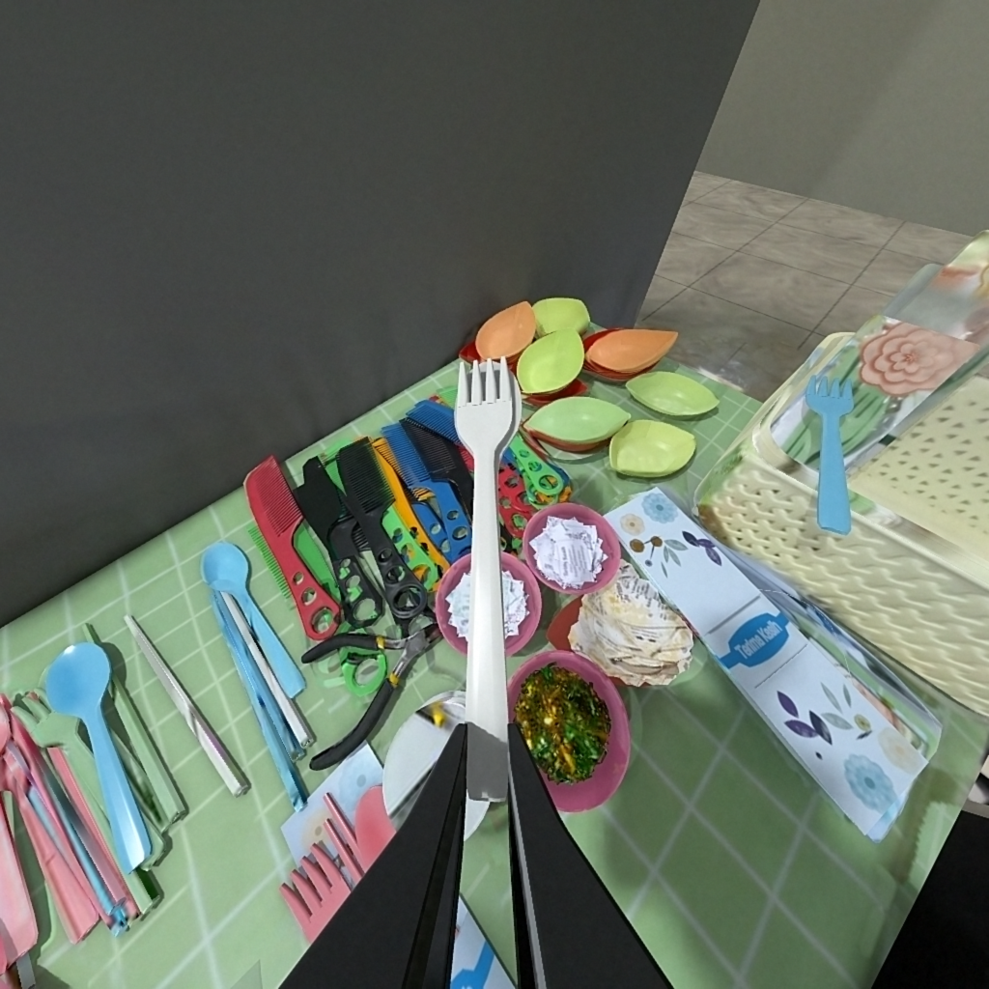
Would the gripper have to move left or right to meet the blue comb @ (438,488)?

Left.

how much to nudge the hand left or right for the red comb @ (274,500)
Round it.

22 centimeters left.

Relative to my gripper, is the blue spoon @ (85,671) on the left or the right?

Left.

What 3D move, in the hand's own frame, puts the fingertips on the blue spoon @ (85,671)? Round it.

31 centimeters left, 8 centimeters down, 13 centimeters forward.

